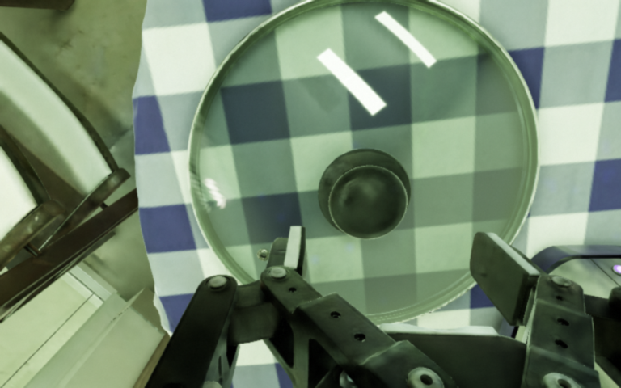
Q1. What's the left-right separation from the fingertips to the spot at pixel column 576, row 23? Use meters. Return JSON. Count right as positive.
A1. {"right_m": 0.131}

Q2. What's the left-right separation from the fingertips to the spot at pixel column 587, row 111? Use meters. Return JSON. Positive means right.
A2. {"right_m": 0.152}

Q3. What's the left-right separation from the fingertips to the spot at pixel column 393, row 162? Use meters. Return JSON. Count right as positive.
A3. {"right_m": 0.015}

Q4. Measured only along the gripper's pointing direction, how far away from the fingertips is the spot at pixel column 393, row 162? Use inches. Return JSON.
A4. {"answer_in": 2.4}

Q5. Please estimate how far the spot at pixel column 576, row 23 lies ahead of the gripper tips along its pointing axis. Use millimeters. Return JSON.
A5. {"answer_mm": 97}

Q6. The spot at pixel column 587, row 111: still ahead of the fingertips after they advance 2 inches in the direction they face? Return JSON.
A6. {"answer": true}

